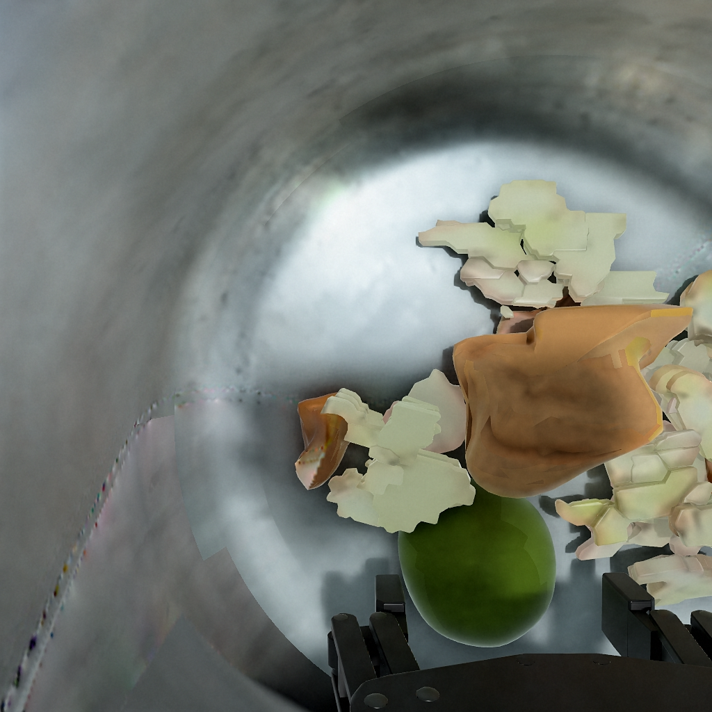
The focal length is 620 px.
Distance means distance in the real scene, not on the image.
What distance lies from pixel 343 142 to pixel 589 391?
10.5 centimetres

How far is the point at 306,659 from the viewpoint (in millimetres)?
214

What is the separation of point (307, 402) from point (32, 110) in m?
0.128

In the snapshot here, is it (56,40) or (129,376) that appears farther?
(129,376)

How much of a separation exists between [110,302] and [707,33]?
0.169 metres

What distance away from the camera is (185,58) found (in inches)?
4.28

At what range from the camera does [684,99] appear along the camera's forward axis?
0.187 meters

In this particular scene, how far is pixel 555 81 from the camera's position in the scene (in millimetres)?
190

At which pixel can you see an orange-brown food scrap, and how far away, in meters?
(317, 443), 0.192 meters

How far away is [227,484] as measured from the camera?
0.213 metres

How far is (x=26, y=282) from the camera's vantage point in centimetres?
10.8

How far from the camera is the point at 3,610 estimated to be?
0.117 meters

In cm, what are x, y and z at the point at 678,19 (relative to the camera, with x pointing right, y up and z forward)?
(8.5, 8.8, 16.4)

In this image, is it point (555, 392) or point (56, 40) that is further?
point (555, 392)

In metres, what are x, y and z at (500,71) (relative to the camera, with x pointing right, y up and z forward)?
(0.043, 0.086, 0.188)

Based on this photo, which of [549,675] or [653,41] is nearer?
[549,675]

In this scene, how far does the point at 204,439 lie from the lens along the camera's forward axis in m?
0.209

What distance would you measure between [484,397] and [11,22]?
138 mm
